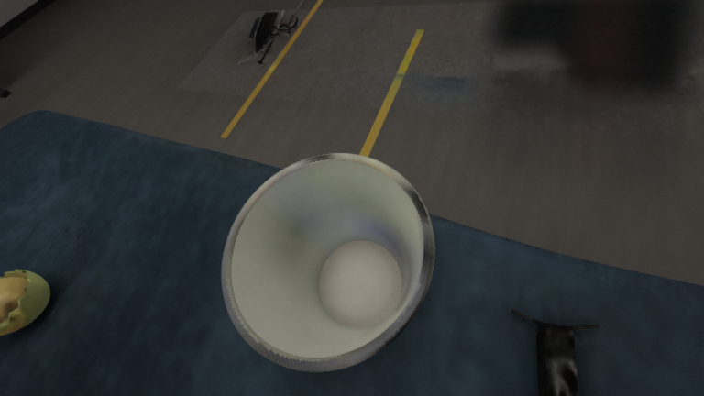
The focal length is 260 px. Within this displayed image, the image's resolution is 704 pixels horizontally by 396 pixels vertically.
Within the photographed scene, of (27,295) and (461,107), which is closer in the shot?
(27,295)

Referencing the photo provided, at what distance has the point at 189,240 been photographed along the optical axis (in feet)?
0.673

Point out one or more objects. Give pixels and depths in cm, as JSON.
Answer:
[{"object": "white cup", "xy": [352, 235], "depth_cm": 16.1}, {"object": "yellow cracked eggshell", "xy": [26, 307], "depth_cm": 18.5}]

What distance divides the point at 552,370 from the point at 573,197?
3.293 feet

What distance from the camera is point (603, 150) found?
922 millimetres

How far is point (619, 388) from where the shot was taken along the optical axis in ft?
0.378

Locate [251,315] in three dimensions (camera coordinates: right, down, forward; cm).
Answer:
(-3.4, 4.0, 8.7)

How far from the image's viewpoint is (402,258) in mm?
135

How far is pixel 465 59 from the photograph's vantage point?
4.235ft

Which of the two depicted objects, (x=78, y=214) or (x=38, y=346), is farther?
(x=78, y=214)

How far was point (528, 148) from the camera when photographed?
0.988m

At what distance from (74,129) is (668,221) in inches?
54.88

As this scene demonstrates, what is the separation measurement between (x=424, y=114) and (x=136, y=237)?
3.837ft

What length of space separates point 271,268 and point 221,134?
5.015 feet

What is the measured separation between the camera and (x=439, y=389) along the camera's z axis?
0.422 ft

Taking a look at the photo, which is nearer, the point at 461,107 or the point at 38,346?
the point at 38,346

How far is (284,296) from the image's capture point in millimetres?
117

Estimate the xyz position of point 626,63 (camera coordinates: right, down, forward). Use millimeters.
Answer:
(1146, -560, 1073)
